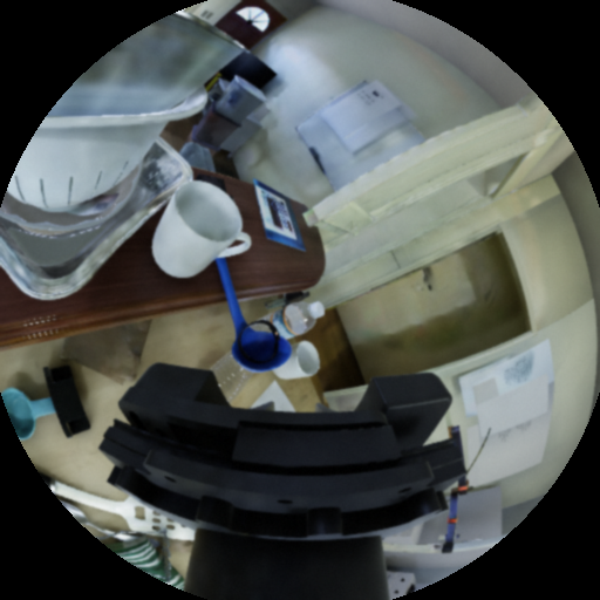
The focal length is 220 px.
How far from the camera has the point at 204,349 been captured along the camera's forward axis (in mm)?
394

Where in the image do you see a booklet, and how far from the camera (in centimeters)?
(274, 226), 44.8 centimeters

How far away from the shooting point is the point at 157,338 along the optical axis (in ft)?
1.07

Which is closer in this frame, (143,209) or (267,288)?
(143,209)

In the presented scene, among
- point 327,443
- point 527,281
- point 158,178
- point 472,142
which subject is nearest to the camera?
point 327,443

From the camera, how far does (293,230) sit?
50.6cm

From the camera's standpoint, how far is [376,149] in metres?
1.41

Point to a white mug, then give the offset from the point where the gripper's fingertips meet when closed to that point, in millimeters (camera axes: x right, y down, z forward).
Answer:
[185, 227], offset (-96, -141, 16)

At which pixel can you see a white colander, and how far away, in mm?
(104, 166), 101 mm

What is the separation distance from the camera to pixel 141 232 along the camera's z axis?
0.21m

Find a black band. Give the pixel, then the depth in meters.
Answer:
(254,361), 0.274 meters

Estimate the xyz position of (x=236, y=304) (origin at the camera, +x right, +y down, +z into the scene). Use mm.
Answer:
(-90, 6, 296)

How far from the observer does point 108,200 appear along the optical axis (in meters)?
0.17

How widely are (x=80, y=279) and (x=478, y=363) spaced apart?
77.56 inches

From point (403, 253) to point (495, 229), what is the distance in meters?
0.77

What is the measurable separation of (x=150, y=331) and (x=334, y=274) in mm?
1601

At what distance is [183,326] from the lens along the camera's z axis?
1.234 ft

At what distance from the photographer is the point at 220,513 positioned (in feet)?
0.07

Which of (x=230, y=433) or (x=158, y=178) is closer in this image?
(x=230, y=433)

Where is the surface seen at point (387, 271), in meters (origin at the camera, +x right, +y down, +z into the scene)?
(0.675, -0.222, 1.568)

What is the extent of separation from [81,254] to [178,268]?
121 millimetres
